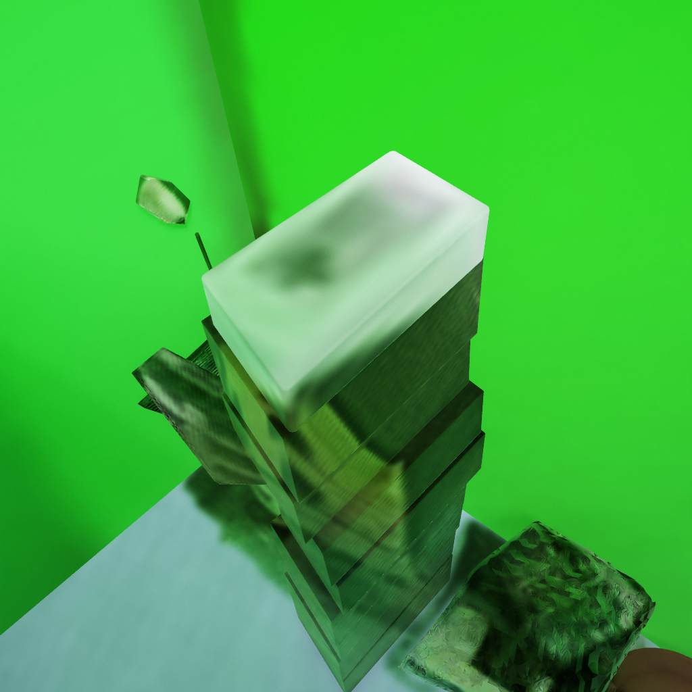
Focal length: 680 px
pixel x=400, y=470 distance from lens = 550mm
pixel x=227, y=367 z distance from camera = 466mm
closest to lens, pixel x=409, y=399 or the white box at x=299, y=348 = the white box at x=299, y=348
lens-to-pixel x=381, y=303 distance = 407mm
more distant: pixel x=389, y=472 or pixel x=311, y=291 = pixel x=389, y=472
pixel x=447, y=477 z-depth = 620mm
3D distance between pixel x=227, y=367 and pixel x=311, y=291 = 91mm
